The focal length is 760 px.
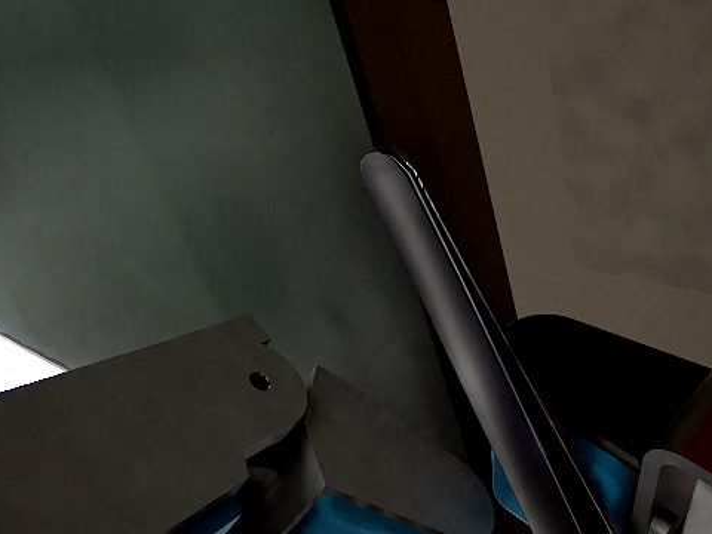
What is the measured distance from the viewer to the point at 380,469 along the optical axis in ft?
0.32

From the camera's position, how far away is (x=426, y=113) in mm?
96

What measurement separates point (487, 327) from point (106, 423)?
4.0 cm

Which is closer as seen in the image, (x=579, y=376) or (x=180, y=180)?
(x=579, y=376)

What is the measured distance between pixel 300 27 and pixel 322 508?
0.181ft

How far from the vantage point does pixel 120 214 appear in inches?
5.53

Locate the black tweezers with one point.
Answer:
[552, 475]

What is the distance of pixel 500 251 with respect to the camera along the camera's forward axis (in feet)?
0.38

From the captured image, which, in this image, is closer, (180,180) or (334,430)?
(334,430)

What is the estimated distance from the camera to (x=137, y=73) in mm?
109

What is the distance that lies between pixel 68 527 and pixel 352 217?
0.05 m

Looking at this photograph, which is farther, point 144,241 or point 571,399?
point 144,241

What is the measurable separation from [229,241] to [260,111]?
0.099 ft

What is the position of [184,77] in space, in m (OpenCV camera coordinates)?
(-0.023, -0.025, 0.102)

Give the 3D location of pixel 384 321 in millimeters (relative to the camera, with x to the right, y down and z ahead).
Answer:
(4, 8, 106)

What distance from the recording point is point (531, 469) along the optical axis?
83 millimetres

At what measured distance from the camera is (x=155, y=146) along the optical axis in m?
0.12

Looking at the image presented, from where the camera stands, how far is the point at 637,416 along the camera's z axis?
3.48 inches
